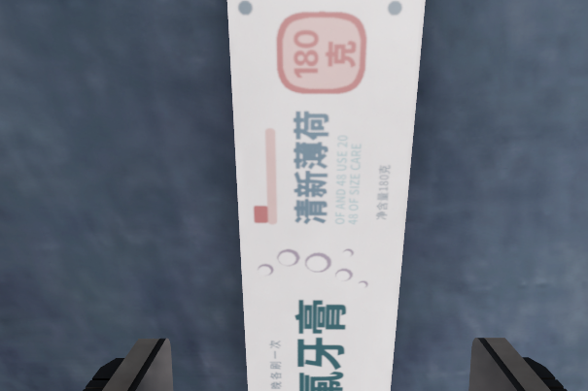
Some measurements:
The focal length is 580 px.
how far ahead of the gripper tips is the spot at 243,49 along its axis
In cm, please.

4.7

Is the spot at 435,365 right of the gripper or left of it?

right

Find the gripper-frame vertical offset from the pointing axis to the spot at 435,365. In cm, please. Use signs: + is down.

5.9

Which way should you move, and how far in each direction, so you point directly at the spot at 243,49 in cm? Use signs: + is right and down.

[-2.3, -8.2]

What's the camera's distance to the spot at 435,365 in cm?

28.3

